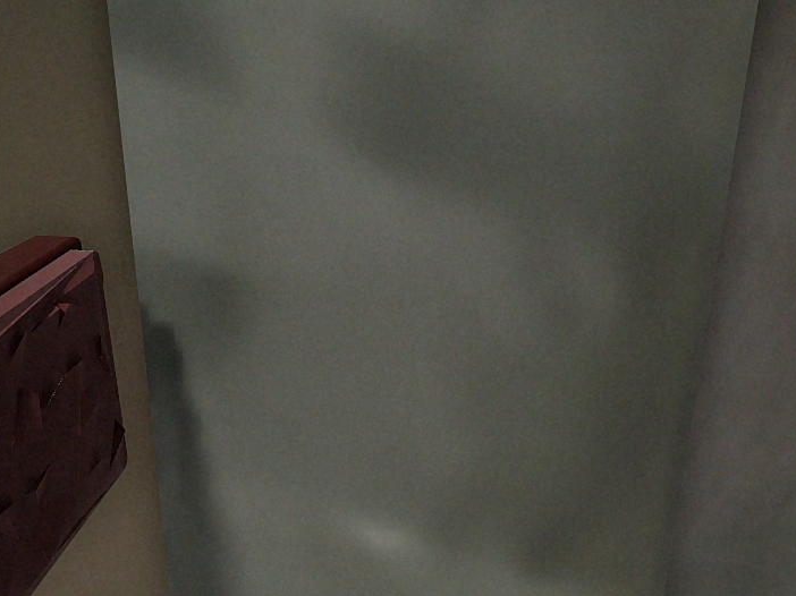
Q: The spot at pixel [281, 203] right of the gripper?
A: no
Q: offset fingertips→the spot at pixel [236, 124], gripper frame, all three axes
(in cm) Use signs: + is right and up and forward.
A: -2.6, 2.0, 1.0
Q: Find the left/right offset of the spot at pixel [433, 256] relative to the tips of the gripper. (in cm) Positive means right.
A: -0.8
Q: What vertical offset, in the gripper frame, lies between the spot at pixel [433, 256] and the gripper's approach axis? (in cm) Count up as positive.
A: 0.8
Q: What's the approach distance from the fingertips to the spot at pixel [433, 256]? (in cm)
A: 1.0
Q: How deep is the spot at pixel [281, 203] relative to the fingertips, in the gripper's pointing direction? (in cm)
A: 1.0
